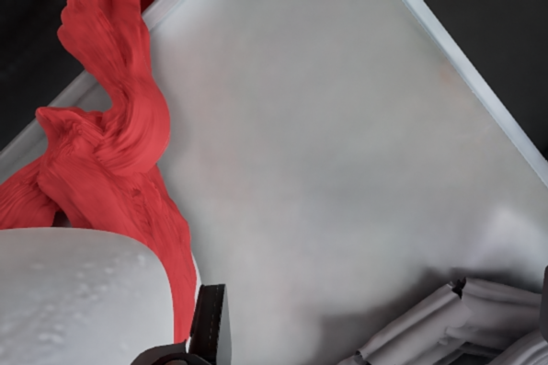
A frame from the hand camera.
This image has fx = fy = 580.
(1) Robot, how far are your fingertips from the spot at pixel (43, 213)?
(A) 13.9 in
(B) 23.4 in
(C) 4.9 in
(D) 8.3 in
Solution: (D)
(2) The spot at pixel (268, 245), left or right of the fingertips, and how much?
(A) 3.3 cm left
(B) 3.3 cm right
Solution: (A)
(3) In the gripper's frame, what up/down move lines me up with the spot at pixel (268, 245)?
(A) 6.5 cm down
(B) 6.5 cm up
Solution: (A)
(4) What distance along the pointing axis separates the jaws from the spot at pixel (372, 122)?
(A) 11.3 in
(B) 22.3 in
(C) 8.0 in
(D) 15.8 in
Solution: (C)
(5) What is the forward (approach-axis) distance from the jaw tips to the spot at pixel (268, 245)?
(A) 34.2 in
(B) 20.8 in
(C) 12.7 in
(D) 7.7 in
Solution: (D)
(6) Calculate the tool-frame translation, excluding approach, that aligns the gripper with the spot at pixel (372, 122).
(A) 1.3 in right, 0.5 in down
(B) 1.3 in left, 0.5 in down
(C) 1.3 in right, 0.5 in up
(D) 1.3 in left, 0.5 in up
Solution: (C)
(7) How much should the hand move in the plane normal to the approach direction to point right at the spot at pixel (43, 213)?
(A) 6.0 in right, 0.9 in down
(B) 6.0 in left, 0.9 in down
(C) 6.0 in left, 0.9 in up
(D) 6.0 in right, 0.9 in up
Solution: (B)
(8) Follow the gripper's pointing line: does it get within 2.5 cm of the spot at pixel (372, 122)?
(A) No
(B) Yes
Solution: (A)
